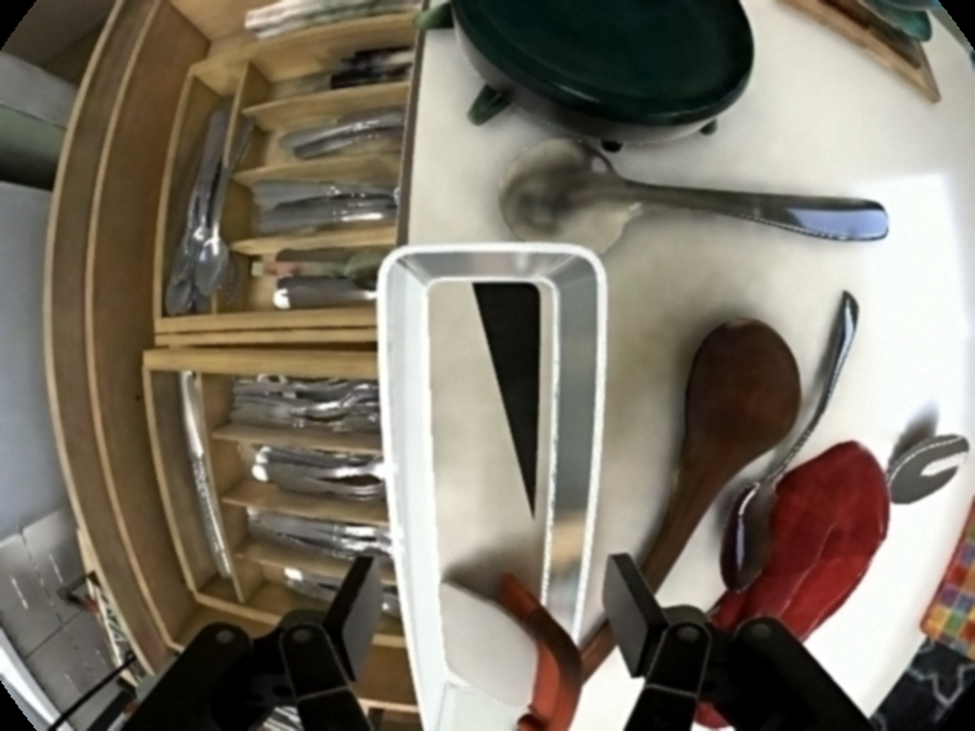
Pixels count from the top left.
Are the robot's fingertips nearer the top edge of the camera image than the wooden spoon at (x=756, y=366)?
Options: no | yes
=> no
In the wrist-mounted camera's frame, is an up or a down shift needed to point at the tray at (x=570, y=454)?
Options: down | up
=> up
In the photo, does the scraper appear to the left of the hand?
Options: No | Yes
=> Yes
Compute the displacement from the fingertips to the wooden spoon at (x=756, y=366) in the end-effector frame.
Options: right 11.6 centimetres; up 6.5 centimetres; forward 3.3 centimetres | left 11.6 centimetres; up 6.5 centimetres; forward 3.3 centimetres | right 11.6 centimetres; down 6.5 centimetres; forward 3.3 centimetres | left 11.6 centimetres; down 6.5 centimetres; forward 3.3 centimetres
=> right 11.6 centimetres; up 6.5 centimetres; forward 3.3 centimetres
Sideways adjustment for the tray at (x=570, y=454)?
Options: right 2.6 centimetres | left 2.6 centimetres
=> right 2.6 centimetres
